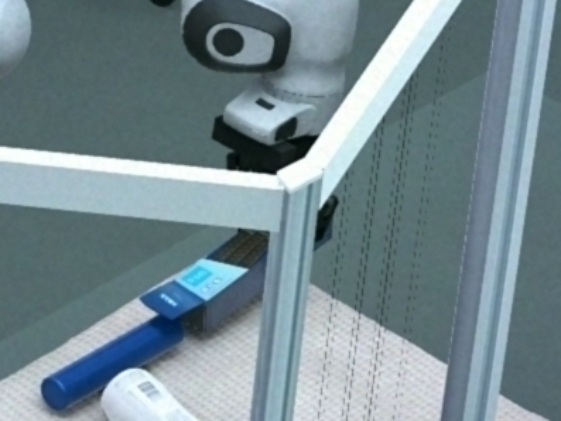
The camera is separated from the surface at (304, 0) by 4.3 m.
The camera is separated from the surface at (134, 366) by 4.4 m.
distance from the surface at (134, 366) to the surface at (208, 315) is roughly 0.1 m
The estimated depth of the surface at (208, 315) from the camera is 4.4 m.
